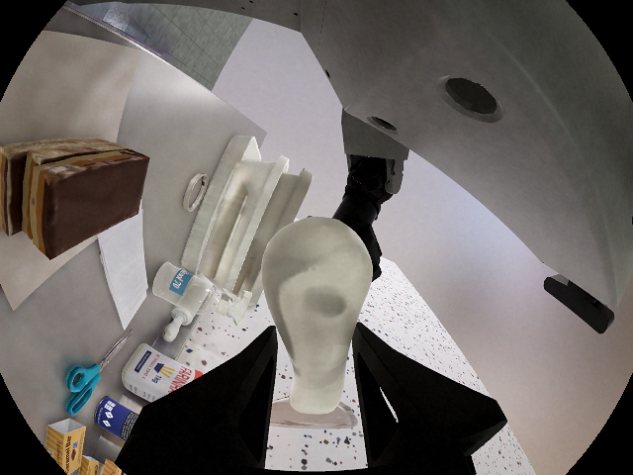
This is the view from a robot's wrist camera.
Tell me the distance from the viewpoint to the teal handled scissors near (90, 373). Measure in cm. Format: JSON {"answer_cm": 18.9}
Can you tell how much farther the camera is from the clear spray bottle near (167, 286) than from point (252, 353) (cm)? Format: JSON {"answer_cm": 33.6}
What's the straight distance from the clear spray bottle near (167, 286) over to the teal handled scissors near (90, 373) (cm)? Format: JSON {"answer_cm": 24.2}
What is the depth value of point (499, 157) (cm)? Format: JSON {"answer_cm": 10.4}
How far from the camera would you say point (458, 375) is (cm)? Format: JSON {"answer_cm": 107.9}
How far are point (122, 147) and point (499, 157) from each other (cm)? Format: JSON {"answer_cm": 27.0}
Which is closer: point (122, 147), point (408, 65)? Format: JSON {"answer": "point (408, 65)"}
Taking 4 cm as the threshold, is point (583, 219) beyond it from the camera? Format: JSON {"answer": true}
